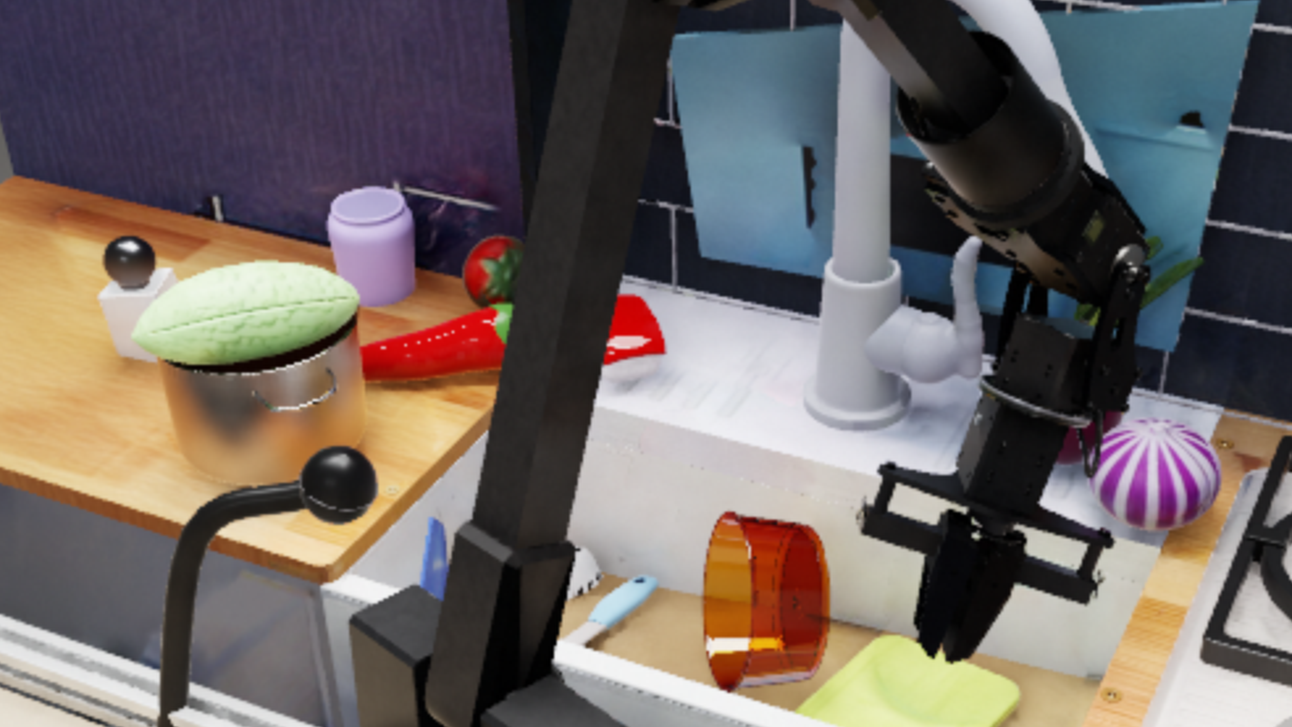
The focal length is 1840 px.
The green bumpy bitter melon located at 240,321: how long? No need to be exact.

0.10 metres

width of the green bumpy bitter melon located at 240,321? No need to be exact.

0.04 metres

